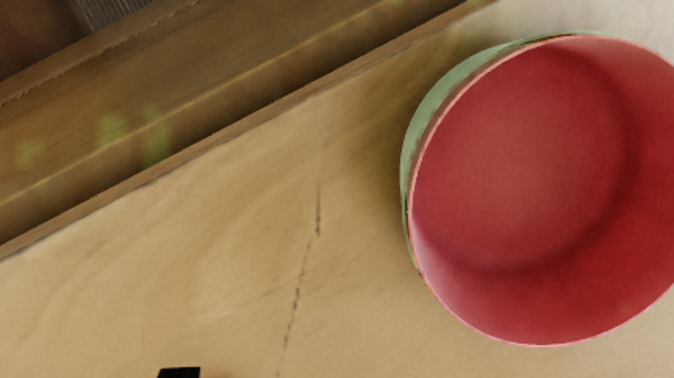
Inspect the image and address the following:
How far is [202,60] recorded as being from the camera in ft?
1.489

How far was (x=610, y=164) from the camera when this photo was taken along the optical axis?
37.1 centimetres

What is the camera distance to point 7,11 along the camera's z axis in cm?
103.1

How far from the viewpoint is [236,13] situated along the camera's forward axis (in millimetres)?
532

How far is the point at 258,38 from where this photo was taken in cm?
43.7

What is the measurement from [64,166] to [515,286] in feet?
0.661

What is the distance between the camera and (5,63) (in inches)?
41.29

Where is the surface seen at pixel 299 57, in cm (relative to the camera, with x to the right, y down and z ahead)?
(-1.7, -5.8, 38.8)

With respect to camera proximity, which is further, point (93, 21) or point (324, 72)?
point (93, 21)

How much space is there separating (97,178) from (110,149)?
0.015 m

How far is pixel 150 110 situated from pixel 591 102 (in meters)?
0.195

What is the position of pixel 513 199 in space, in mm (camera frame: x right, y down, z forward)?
(73, 4, 367)

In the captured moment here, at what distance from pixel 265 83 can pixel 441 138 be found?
0.086m

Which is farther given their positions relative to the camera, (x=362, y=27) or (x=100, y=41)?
(x=100, y=41)

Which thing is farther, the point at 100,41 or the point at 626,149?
the point at 100,41

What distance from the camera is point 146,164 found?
39.1 centimetres

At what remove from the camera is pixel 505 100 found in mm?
353
